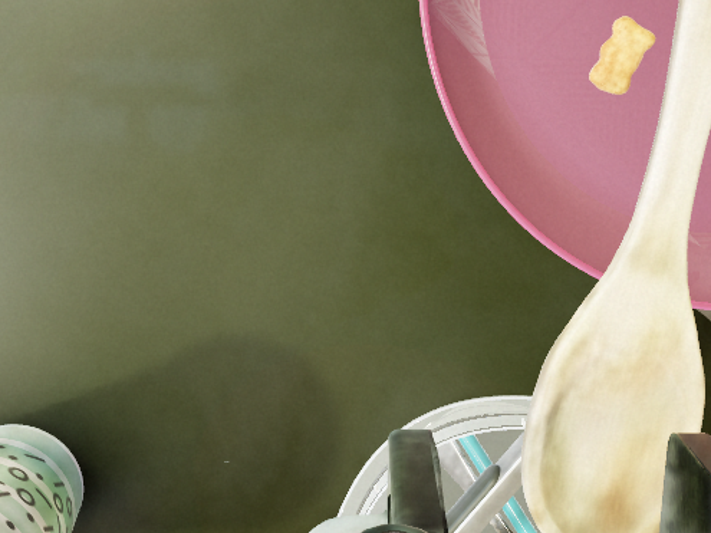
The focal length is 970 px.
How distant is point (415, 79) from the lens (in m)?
0.41

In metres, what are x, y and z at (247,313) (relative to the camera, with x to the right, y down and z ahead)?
(-0.048, 0.021, 0.430)

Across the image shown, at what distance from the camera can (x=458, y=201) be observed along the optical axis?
0.42m

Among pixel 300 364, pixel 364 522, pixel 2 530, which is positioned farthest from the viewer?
pixel 300 364

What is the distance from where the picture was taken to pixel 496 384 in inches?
17.23

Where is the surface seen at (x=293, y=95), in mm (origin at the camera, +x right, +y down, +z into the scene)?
(-26, -72, 410)

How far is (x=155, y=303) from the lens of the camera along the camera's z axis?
42.9cm

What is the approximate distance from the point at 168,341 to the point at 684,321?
0.793 feet

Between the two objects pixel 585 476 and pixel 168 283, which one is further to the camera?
pixel 168 283

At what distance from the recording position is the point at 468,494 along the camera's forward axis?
0.34 metres

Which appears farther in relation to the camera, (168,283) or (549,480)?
(168,283)

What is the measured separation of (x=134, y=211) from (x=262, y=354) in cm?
8.4

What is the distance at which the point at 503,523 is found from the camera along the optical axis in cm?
42.0

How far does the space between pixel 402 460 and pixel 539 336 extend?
0.29 metres

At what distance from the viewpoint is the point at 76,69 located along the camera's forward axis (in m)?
0.41

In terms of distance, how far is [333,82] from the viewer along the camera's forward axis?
0.41 m

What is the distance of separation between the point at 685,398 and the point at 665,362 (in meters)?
0.01
